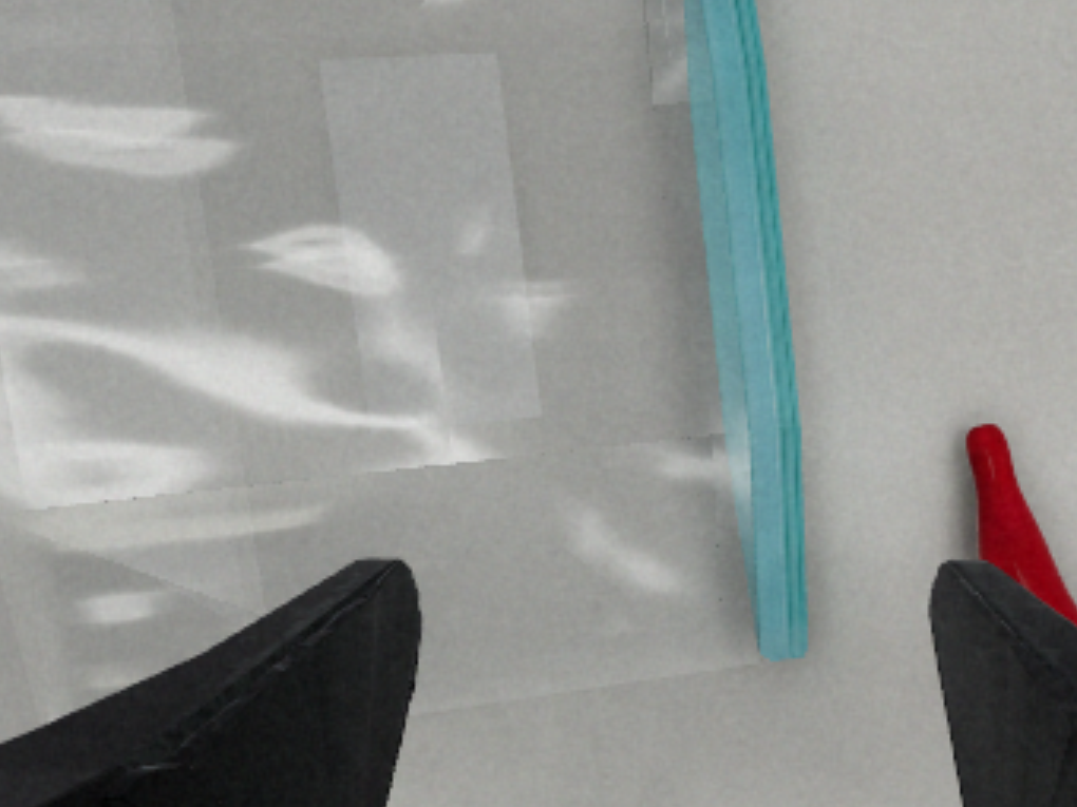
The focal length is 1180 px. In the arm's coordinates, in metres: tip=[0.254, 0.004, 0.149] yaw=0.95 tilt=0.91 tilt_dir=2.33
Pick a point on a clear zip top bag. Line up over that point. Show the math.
Clear zip top bag: at (267, 90)
Going straight down, the gripper lands at: (563, 502)
Error right in the image ≈ -0.063 m
Error up in the image ≈ 0.093 m
Image right, in the arm's axes = (cos(yaw), sin(yaw)) = (cos(0.95), sin(0.95)) = (0.582, 0.813)
Image up, in the arm's axes = (-sin(yaw), cos(yaw)) = (-0.813, 0.582)
Move = error right × image right + error up × image up = -0.063 × (0.582, 0.813) + 0.093 × (-0.813, 0.582) = (-0.112, 0.003) m
Target = tip + move = (0.254, 0.004) + (-0.112, 0.003) = (0.142, 0.007) m
Length of the move = √((-0.112)² + 0.003²) = 0.112 m
Already lined up (within 0.02 m)? 0.112 ≥ 0.02, so no
